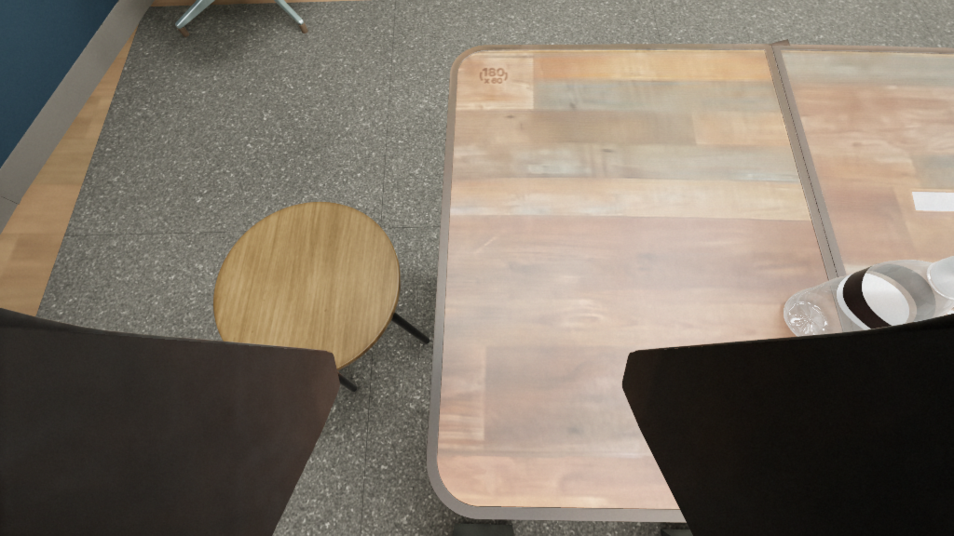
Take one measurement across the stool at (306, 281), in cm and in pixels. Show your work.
True size ≈ 37.6 cm
Endpoints: (229, 251), (406, 321)
Apparent size = √((406 − 229)² + (321 − 251)²) = 190 px
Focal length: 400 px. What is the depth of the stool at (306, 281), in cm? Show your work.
Distance = focal length × true size ÷ apparent size = 400 × 37.6 ÷ 190 = 79.2 cm
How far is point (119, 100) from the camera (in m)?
1.448
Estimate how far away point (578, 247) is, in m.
0.479
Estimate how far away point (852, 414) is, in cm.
4.3
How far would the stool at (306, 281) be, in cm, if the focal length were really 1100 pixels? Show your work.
Distance = focal length × true size ÷ apparent size = 1100 × 37.6 ÷ 190 = 217.7 cm
